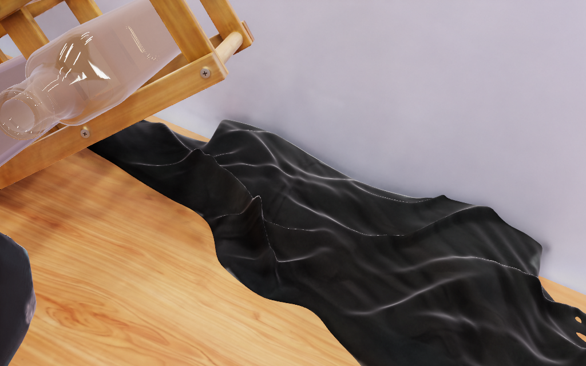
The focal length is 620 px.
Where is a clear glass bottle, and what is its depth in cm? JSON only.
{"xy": [119, 50], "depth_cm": 41.9}
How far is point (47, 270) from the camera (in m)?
0.449
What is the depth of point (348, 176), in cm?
72.3
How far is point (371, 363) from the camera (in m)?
0.460
